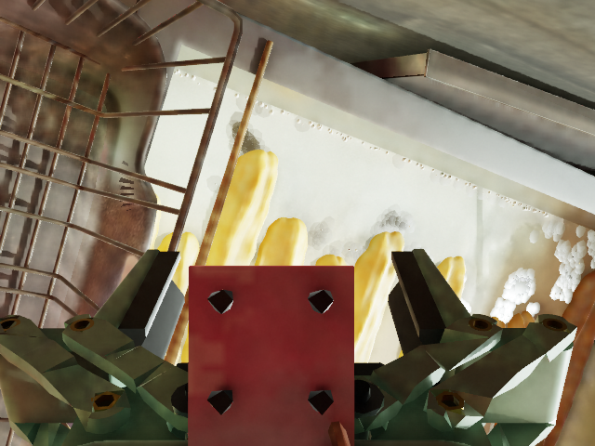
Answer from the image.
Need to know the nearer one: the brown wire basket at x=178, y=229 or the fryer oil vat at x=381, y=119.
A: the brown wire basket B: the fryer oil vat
A
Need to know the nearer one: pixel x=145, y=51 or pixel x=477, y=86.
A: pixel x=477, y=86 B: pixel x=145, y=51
B
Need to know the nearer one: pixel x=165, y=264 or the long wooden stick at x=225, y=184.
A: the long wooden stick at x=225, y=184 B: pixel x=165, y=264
B
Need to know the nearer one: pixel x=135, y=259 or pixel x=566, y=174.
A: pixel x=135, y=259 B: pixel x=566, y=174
A
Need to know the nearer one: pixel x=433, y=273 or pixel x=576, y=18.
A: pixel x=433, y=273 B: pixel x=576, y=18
A
